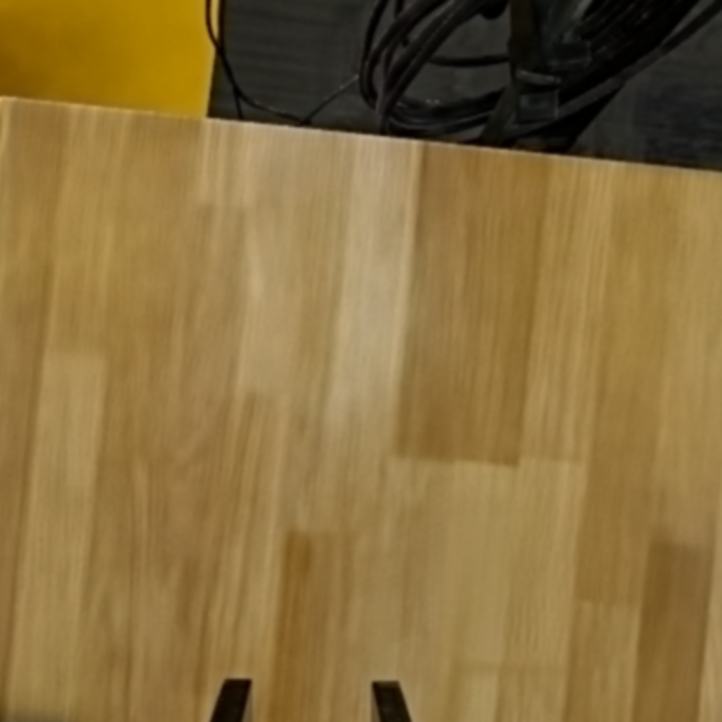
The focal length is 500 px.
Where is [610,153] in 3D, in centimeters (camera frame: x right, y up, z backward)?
(45.5, 37.2, -104.7)

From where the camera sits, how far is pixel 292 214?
21.1cm

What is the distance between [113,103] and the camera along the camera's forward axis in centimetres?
97.8

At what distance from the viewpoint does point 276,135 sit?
0.704 feet

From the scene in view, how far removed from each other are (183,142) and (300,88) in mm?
905

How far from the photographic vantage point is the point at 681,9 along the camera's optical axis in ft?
1.353

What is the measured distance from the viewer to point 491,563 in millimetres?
198

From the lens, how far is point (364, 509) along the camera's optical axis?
0.196 m

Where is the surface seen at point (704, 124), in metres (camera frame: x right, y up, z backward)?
(0.632, 0.423, -1.071)

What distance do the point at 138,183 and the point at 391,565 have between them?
18.8 cm

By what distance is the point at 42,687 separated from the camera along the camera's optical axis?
0.174m

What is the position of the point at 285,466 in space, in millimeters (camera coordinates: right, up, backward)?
(-33, -46, -196)

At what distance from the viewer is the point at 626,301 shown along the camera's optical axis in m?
0.217

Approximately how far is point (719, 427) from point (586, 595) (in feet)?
0.283

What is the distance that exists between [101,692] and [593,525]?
0.211m

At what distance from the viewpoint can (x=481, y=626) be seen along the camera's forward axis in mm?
194

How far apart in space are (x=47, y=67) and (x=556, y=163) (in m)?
1.127
